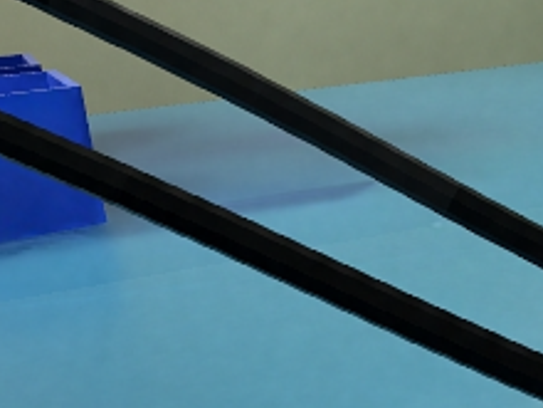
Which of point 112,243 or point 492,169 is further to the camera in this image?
point 492,169

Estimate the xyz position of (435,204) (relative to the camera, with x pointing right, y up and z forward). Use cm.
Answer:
(2.7, 0.0, 14.4)

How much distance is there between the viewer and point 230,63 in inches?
5.90

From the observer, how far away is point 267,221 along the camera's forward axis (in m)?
1.628

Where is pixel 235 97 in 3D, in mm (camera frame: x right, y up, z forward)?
(-5, 17, 149)

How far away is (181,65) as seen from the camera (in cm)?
15.0

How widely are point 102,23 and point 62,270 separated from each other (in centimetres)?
137.4

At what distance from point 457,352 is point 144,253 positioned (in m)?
1.423

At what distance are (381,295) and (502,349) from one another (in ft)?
0.061

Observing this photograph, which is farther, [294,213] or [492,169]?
[492,169]

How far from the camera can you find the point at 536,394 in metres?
0.120

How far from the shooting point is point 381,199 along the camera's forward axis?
5.534 feet

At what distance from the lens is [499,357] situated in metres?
0.121

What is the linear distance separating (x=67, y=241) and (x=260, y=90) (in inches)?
61.06

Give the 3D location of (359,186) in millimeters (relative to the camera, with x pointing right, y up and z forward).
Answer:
(177, 34, 1802)

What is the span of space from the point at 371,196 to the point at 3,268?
0.646 m

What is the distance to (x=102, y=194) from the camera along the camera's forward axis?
0.136 metres

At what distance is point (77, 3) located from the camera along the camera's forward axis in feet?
0.497

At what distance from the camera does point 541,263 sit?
0.142 meters

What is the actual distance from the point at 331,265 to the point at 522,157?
72.83 inches
